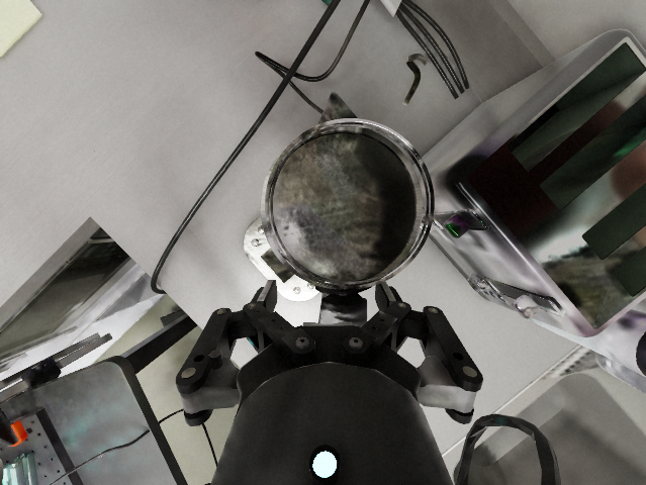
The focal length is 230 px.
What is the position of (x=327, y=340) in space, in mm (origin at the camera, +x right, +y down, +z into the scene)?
(2, 53, 124)

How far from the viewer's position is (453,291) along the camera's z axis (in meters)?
0.415

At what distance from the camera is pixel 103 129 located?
401 mm

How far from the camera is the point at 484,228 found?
23.3 centimetres

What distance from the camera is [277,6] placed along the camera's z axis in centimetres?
38.2

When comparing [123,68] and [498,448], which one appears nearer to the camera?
[123,68]

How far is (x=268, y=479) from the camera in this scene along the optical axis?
0.051 m

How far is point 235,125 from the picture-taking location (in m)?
0.398

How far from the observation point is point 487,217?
22.9 cm

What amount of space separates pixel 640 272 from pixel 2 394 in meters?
0.951

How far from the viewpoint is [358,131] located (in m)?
0.156

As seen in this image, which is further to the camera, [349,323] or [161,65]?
[161,65]

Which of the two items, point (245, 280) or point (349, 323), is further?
point (245, 280)

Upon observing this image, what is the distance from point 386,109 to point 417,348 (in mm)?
426

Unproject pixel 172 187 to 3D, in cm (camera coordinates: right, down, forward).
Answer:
(-26.5, -9.7, 40.7)

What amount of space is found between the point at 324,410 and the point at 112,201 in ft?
1.720

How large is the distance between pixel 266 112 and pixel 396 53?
25.0 cm
